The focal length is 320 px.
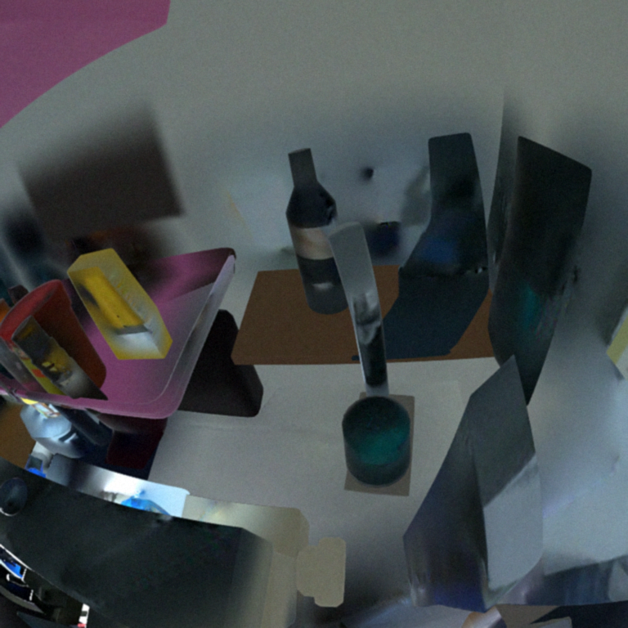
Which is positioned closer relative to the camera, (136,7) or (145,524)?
(145,524)

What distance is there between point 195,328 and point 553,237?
0.382m

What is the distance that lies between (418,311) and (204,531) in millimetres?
384

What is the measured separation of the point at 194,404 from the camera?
54.8 cm

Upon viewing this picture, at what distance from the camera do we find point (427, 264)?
0.413 meters

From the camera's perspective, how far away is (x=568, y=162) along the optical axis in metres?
0.201

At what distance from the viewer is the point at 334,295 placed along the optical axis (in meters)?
0.442

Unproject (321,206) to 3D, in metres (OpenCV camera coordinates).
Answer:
(0.009, -0.125, 0.360)

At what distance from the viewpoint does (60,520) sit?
14.6cm

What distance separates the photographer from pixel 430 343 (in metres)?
0.401

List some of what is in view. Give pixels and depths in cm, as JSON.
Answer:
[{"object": "grey-blue container", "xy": [456, 551], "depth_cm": 16.8}, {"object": "dark teal cylinder", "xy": [373, 424], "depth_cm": 17.5}, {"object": "yellow block", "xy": [129, 307], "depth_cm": 31.7}, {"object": "small beige block", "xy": [320, 576], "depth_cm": 26.1}, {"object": "dark blue bag", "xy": [445, 280], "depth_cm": 43.1}]

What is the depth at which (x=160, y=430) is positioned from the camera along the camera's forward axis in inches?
20.68

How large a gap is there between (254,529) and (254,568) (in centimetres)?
19.0

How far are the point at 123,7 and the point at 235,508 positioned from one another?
0.575 meters

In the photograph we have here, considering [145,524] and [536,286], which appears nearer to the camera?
[145,524]

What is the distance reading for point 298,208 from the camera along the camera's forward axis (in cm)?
36.4

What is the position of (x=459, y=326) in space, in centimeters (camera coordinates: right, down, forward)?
(20.3, 1.8, 41.5)

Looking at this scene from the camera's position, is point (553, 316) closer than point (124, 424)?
Yes
